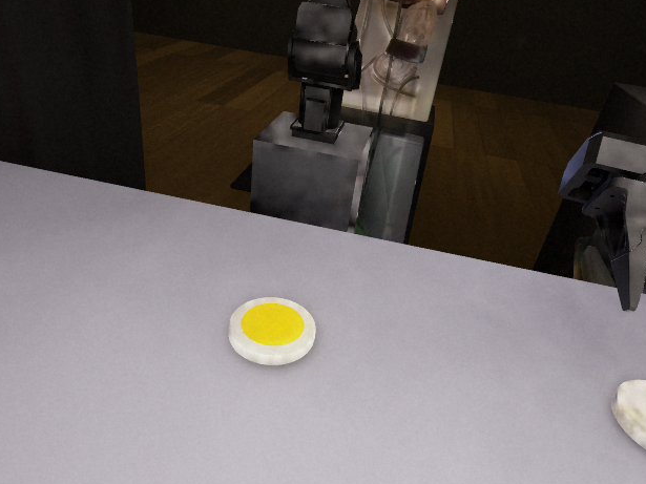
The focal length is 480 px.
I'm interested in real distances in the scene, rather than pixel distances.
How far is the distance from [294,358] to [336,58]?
0.40m

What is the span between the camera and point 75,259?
1.175 ft

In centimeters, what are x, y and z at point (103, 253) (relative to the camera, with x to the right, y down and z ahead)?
(-17.0, 0.9, 36.9)

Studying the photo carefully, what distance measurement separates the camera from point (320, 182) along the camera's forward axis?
0.63 m

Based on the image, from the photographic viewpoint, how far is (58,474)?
0.724ft

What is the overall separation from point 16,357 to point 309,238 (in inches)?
9.16

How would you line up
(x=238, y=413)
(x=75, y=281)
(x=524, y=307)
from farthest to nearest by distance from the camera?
1. (x=524, y=307)
2. (x=75, y=281)
3. (x=238, y=413)

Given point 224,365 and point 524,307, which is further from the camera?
point 524,307

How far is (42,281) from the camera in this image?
1.091ft

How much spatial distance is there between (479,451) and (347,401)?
7.6 cm

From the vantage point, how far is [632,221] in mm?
289

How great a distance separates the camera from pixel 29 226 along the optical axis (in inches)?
15.29

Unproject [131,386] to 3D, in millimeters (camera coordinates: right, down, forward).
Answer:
(-107, 81, 267)

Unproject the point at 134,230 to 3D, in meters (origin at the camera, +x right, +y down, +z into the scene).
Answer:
(-0.158, -0.010, 0.402)

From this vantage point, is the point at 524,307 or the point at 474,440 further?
the point at 524,307

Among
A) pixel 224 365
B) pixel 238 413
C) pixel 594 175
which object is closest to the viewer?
pixel 238 413

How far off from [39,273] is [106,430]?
0.502 ft

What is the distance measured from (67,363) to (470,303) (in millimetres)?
279

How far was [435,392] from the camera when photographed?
0.952ft

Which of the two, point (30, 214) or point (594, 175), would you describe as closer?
point (594, 175)

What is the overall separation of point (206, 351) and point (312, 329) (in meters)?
0.07

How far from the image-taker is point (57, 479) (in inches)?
8.60

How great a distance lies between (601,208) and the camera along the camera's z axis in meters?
0.32
